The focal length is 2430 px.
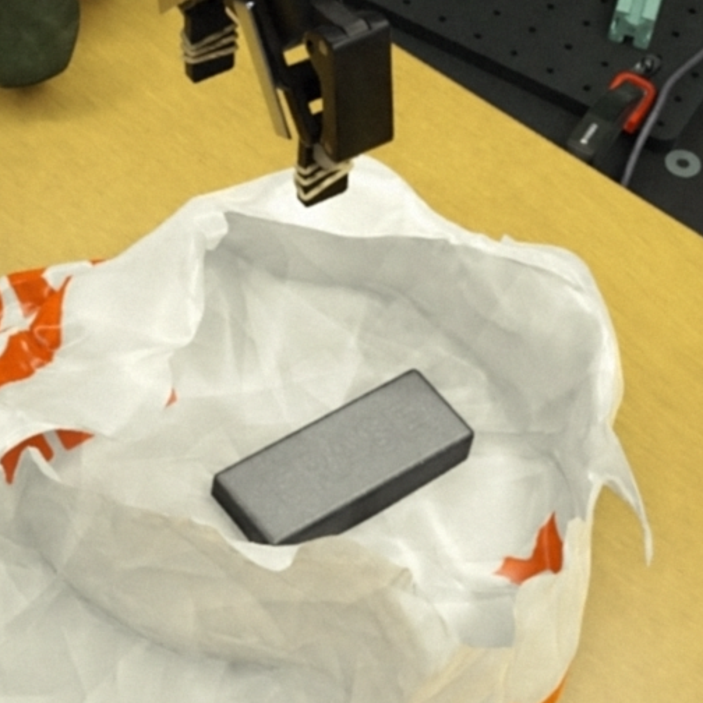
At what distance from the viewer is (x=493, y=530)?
1.18 meters

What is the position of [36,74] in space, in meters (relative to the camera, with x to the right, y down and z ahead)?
(-0.169, -0.149, 1.305)

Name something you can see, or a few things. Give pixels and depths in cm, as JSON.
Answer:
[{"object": "dark grey duster", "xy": [373, 463], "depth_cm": 116.1}]

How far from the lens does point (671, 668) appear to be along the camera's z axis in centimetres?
115.4

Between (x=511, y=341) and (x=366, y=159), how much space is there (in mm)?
113

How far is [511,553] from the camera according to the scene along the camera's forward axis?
117.3 centimetres

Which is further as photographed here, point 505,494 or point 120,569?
point 505,494

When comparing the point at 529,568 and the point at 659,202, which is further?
the point at 659,202

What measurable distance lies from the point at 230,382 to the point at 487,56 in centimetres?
37.6

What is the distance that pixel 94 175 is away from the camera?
1299mm

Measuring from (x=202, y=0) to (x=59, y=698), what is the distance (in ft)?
1.00

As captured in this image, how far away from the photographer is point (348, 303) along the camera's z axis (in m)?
1.24

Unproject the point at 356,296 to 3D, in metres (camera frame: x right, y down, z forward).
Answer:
(0.002, -0.028, 1.238)

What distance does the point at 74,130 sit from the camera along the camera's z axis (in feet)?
4.32

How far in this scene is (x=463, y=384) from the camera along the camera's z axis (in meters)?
1.23

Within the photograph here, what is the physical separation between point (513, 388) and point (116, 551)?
0.919 ft

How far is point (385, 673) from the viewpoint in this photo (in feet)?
3.22

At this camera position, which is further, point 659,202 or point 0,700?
point 659,202
